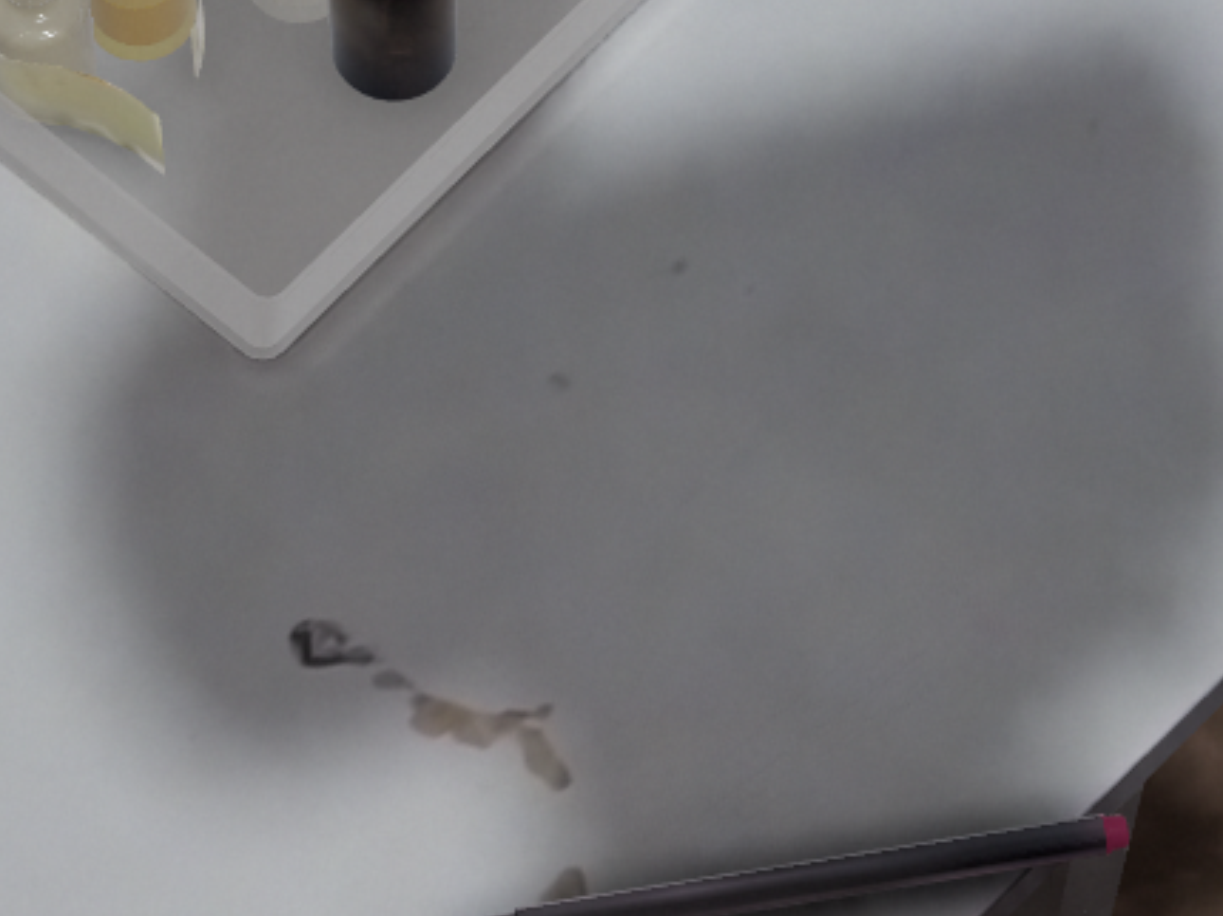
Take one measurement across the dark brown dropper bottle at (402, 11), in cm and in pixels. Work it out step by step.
Actual span ≈ 2.8 cm
Endpoints: (327, 11), (457, 11)
Apparent span = 457 - 327 = 130 px
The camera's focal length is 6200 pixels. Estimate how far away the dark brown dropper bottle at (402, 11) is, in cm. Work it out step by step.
Distance from the camera = focal length × actual span / apparent span = 6200 × 2.8 / 130 = 133.5 cm
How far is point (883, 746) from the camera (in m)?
1.315
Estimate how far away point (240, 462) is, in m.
1.340
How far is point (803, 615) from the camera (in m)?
1.328
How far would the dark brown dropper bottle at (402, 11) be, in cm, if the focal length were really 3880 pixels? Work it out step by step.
Distance from the camera = focal length × actual span / apparent span = 3880 × 2.8 / 130 = 83.6 cm
